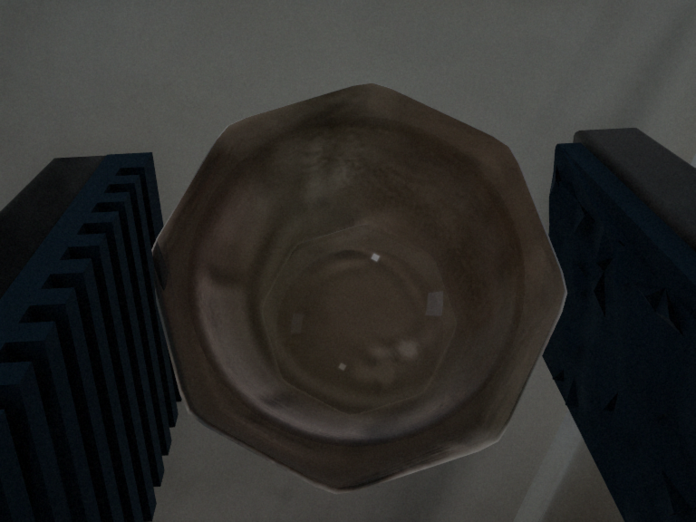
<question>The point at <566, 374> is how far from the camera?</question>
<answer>approximately 7.0 cm</answer>
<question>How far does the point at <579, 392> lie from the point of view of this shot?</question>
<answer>approximately 6.8 cm</answer>
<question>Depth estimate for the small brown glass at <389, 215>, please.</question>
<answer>approximately 8.3 cm</answer>
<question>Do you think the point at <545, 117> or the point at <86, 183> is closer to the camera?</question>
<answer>the point at <86, 183></answer>
